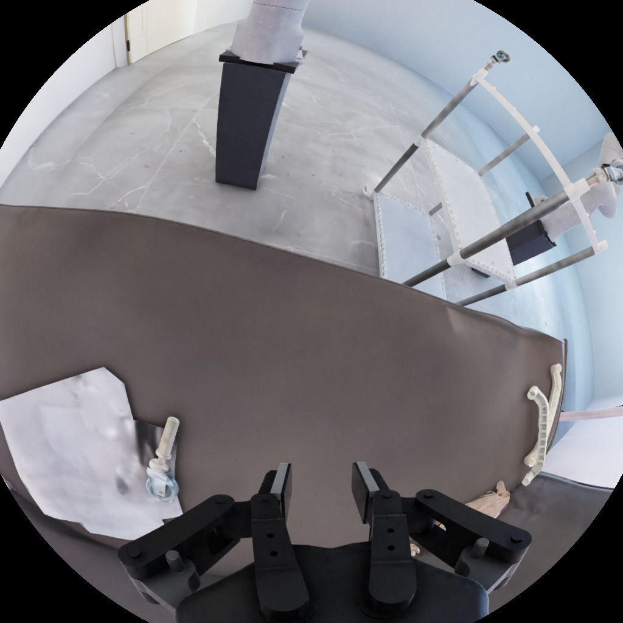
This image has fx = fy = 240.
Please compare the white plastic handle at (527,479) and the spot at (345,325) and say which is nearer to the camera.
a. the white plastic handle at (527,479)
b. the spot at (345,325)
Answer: b
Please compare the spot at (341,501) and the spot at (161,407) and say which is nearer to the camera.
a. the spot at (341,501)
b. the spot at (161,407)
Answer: b
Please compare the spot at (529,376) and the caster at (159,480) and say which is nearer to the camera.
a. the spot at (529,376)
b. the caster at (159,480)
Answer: b
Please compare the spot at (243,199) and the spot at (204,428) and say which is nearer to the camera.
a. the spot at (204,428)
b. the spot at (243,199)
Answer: a
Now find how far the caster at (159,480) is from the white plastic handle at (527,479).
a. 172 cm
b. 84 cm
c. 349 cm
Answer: b
